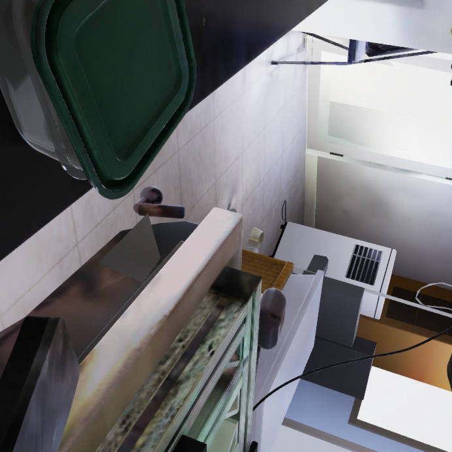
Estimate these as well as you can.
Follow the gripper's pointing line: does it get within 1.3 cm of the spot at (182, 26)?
no
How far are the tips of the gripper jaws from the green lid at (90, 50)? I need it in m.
0.109 m
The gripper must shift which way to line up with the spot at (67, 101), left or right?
left
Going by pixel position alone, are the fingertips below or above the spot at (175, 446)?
above
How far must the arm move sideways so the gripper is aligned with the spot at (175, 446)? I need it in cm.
left 5.8 cm
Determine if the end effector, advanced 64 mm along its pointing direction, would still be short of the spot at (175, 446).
yes
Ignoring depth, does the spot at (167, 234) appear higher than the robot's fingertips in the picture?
yes
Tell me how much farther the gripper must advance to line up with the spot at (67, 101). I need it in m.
0.078 m
